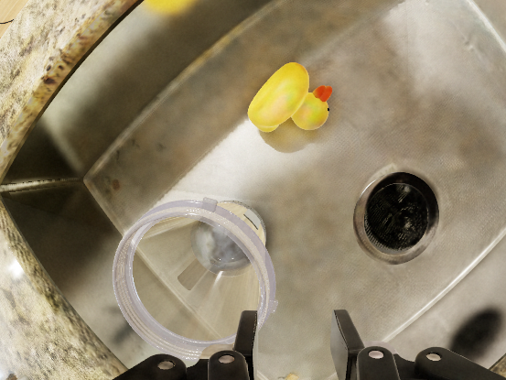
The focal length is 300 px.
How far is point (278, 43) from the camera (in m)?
0.288
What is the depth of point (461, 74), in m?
0.285
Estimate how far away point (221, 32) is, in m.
0.273
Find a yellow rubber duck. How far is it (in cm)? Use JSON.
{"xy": [267, 102], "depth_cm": 24.6}
